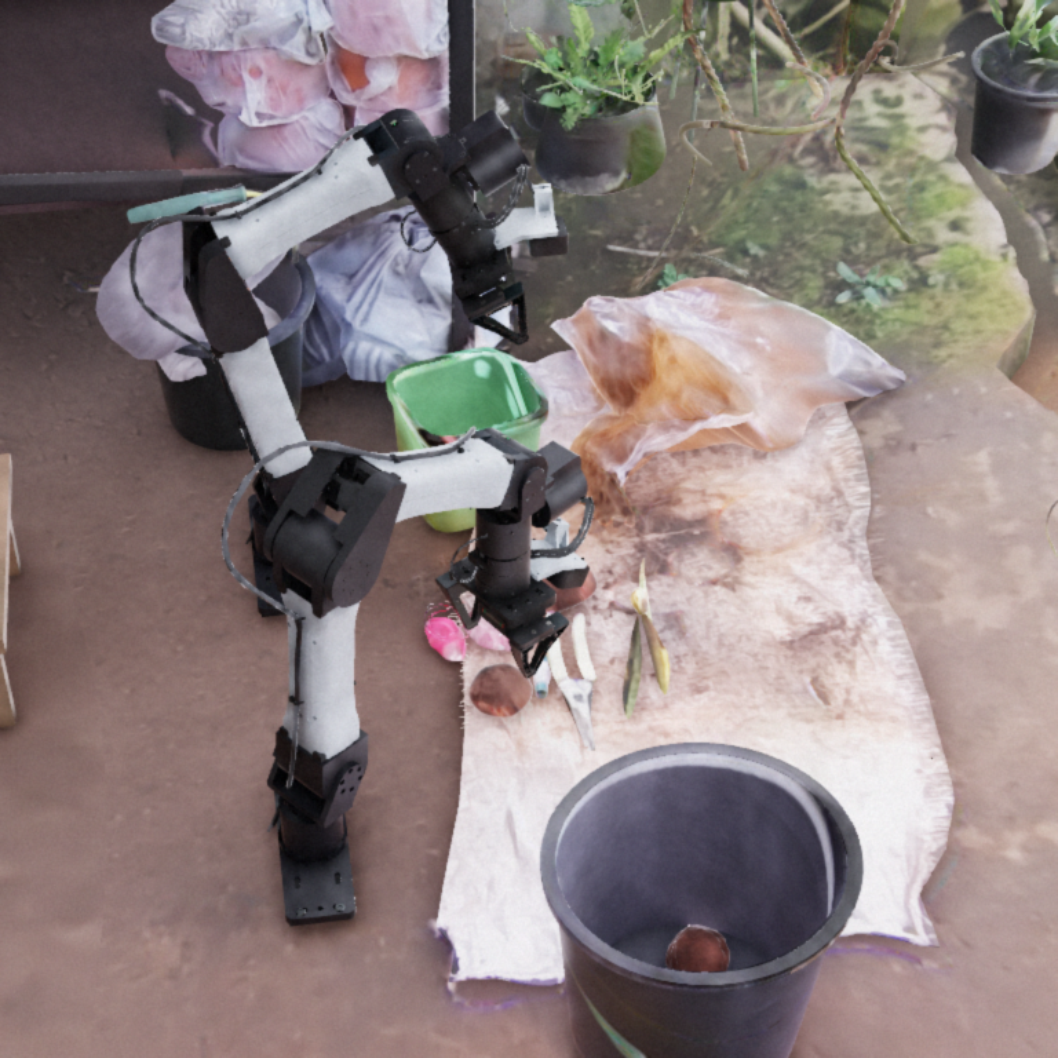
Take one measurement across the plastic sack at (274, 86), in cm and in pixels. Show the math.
True size ≈ 16.0 cm
Endpoints: (194, 85), (330, 88)
Apparent size = √((330 - 194)² + (88 - 85)²) = 136 px
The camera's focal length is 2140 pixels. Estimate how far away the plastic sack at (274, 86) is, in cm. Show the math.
Depth = focal length · true size / apparent size = 2140 · 16.0 / 136 = 251.8 cm
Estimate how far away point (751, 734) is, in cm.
230.9
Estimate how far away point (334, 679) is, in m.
2.020
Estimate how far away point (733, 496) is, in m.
2.591
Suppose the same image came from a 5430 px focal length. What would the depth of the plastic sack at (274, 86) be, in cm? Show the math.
Depth = focal length · true size / apparent size = 5430 · 16.0 / 136 = 638.8 cm
